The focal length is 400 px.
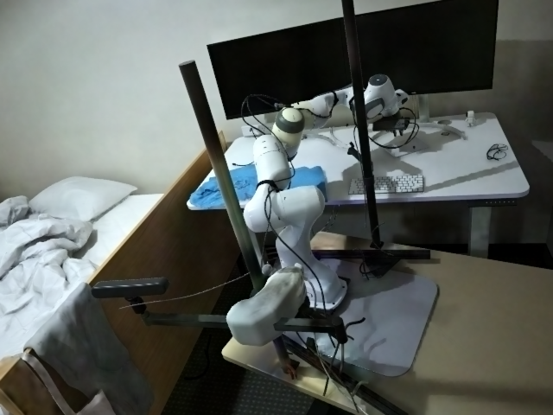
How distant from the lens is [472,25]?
1.561 meters

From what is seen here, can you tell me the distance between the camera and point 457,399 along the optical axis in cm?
101.0

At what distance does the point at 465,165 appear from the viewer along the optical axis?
5.155 ft

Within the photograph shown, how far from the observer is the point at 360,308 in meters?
1.316

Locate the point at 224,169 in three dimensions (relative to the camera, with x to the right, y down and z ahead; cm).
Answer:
(-10.8, -8.0, 83.3)

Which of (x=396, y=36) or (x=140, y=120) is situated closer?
(x=396, y=36)

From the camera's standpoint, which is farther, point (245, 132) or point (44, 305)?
point (245, 132)

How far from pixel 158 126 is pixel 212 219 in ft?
2.429

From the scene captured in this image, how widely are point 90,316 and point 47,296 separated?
591mm

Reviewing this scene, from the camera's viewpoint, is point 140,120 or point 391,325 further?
point 140,120

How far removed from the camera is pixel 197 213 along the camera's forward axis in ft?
6.686

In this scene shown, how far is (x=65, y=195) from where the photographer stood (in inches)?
95.86

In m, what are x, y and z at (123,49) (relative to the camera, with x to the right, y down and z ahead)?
(-0.855, -0.884, 2.251)

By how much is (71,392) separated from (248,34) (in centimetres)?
172.3

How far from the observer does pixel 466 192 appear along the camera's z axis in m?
1.423

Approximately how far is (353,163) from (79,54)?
1.735 meters

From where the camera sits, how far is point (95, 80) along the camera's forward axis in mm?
2412

